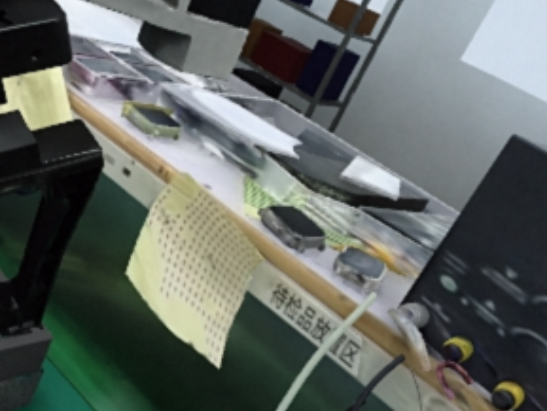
**How far away does the dark gray watch @ (x=298, y=237) sit from the point where this was shot?**
49.5 centimetres.

**At what distance from the camera does the point at (x=156, y=36) appear?**
22.6 centimetres.

**In this picture, how far from the camera is the yellow sticker sheet @ (x=182, y=250)?**
54.0 centimetres.

**how far away is the point at (x=506, y=302) from the camera in this shot**
43.6 centimetres.

**In this picture, how far from the camera is the point at (x=282, y=207)?**
52.8 centimetres.

**Tell me the distance from the viewpoint to the point at (x=169, y=271).**
54.7 centimetres.

**For the log: distance between the dark gray watch @ (x=298, y=237) and the yellow sticker sheet @ (x=182, y=250)?**
10.5 centimetres.

**What distance is the point at (x=23, y=146) from the camera at?**
15.5 centimetres.

